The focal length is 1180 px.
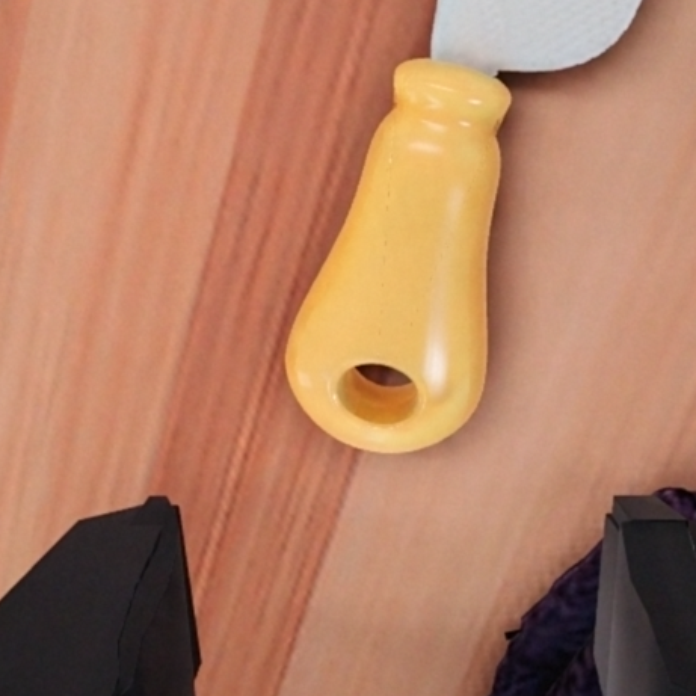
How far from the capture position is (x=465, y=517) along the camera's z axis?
0.609 feet

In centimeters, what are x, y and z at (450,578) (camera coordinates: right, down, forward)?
(1.7, 3.7, 19.0)

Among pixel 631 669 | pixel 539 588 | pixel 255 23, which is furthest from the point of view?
pixel 539 588

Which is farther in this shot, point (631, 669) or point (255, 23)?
point (255, 23)

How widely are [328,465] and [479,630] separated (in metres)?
0.04

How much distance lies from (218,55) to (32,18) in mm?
24

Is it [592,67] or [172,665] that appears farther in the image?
[592,67]

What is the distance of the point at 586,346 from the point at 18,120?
8.6cm

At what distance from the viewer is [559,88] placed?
16.1 cm

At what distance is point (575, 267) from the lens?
170mm

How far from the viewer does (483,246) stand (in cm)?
15.8

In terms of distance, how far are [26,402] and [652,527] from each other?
102 mm

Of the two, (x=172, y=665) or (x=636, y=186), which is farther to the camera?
(x=636, y=186)

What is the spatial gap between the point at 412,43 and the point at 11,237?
0.06 meters

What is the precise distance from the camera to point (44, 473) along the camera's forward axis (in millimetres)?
185

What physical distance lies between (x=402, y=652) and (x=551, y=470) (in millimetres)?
41

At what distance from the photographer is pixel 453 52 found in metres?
0.15

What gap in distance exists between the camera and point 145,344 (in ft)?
0.58

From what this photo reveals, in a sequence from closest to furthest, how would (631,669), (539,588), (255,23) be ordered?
(631,669) → (255,23) → (539,588)

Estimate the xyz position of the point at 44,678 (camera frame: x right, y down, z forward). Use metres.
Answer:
(-0.025, 0.028, 0.099)

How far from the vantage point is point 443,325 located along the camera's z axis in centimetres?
15.7

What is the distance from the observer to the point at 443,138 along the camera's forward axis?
0.15 metres

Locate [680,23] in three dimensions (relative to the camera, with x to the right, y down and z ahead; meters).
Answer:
(0.044, -0.043, 0.158)
